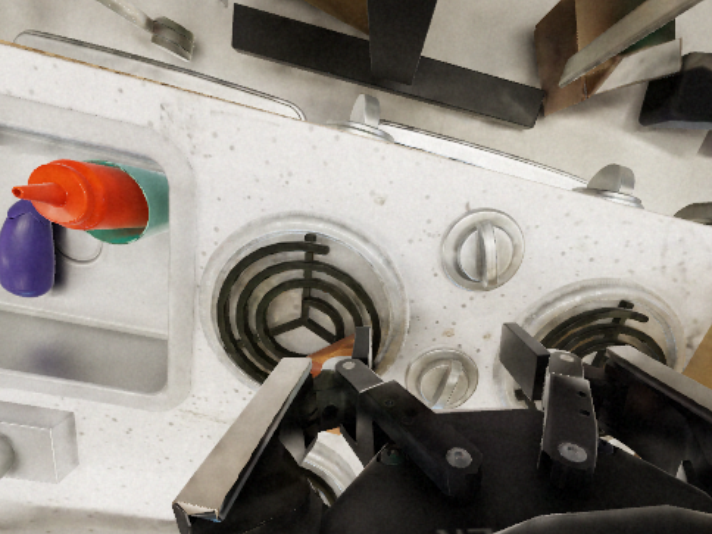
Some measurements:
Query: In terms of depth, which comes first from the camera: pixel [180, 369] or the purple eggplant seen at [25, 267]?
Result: pixel [180, 369]
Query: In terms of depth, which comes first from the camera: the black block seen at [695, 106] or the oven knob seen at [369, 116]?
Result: the oven knob
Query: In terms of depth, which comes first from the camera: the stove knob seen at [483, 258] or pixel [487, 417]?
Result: pixel [487, 417]
